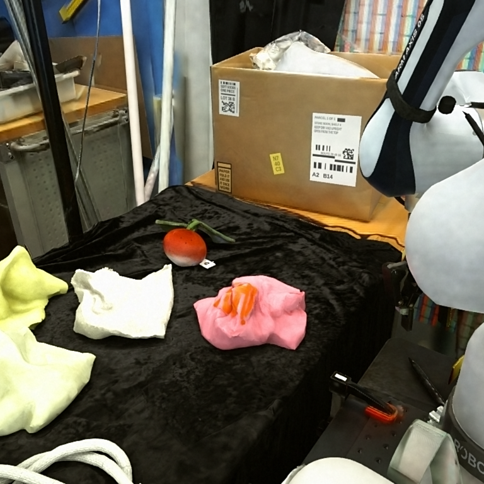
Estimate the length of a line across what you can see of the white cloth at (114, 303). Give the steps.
Actual size ≈ 15.6 cm
Endpoints: (79, 305), (173, 300)
Apparent size = √((173 − 79)² + (305 − 300)²) = 94 px
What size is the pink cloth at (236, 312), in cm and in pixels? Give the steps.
Actual size ≈ 17.6 cm
Endpoints: (196, 312), (305, 312)
Apparent size = 305 − 196 = 109 px
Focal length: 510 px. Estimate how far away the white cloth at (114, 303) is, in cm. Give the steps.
Depth = focal length × actual size / apparent size = 510 × 15.6 / 94 = 84.6 cm
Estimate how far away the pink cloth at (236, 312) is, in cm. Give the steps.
Depth = focal length × actual size / apparent size = 510 × 17.6 / 109 = 82.3 cm
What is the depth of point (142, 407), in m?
0.691
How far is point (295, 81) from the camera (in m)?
1.073
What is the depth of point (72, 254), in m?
1.000
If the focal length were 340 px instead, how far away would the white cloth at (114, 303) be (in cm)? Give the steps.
Depth = focal length × actual size / apparent size = 340 × 15.6 / 94 = 56.4 cm
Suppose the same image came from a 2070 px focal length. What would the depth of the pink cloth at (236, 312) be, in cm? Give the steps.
Depth = focal length × actual size / apparent size = 2070 × 17.6 / 109 = 334.2 cm
